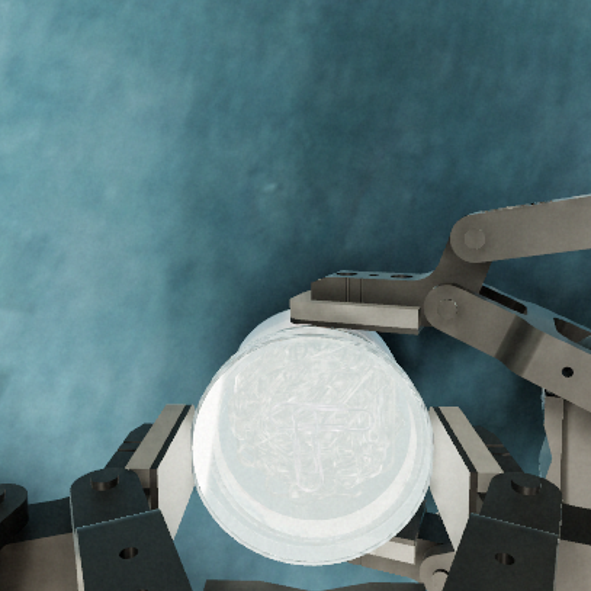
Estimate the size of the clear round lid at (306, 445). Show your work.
True size ≈ 6.1 cm
Endpoints: (190, 445), (432, 445)
Size in pixels = 432 - 190 = 242 px
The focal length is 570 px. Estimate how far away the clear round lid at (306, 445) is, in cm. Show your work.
Distance = focal length · true size / size in pixels = 570 · 6.1 / 242 = 14.4 cm
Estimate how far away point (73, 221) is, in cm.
18.7
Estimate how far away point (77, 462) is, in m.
0.20
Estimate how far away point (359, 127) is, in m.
0.18
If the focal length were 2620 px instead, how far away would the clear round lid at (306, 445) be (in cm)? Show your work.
Distance = focal length · true size / size in pixels = 2620 · 6.1 / 242 = 66.0 cm
